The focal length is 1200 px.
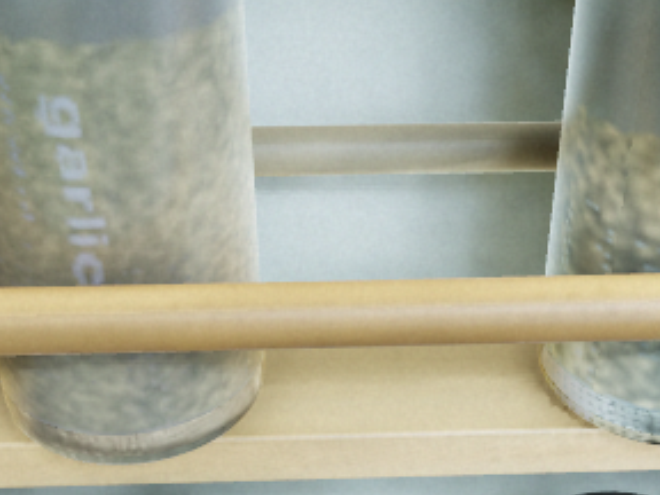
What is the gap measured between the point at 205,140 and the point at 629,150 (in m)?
0.06

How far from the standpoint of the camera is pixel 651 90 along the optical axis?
0.559 feet

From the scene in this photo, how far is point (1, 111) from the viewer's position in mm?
165

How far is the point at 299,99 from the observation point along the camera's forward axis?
242mm

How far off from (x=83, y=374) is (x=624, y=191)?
3.48 inches

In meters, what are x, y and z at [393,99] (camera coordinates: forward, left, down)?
(0.242, -0.013, -0.029)

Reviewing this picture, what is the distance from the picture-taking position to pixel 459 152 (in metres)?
0.23

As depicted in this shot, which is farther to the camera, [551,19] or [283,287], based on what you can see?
[551,19]

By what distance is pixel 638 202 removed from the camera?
0.590ft

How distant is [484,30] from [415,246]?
5.0cm

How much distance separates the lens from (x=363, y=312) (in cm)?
17.0

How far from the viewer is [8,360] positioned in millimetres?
196

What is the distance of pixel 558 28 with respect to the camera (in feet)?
0.77

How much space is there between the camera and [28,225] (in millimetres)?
175

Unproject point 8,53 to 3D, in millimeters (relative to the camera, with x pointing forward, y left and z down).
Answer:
(160, 42, -25)

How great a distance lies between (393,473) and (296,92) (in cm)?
7.8

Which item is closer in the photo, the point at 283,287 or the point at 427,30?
the point at 283,287

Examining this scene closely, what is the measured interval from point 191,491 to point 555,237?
5.32 inches

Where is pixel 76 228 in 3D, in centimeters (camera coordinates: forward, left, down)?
(17.3, 3.6, -0.3)
